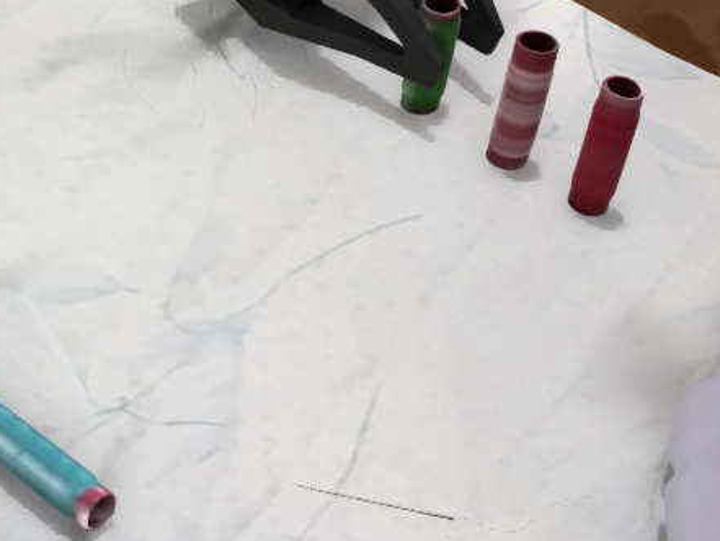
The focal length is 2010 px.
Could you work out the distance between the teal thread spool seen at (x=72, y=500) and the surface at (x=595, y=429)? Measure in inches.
7.0
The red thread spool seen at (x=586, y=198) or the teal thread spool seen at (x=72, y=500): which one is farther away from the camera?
red thread spool
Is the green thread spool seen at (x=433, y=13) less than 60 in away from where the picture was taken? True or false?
True
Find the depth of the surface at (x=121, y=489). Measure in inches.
24.4
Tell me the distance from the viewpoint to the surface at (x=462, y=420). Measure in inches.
26.0
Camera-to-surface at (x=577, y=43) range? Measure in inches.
31.7
